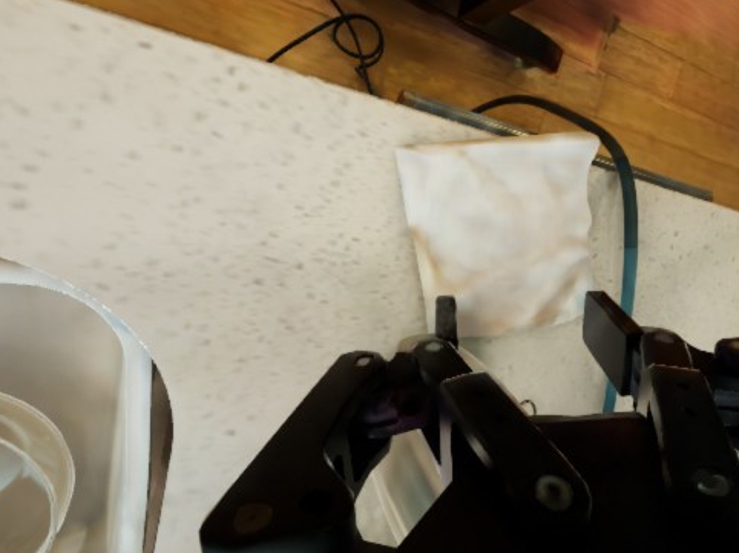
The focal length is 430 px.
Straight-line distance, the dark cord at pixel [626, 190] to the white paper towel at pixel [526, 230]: 7 cm.
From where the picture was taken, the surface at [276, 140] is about 21 cm away.
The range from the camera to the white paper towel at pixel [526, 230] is 25 cm.
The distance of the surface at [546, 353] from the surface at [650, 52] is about 142 cm.
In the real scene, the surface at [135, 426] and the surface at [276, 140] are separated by 18 cm, point to point.
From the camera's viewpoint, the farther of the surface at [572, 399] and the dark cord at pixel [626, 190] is the surface at [572, 399].
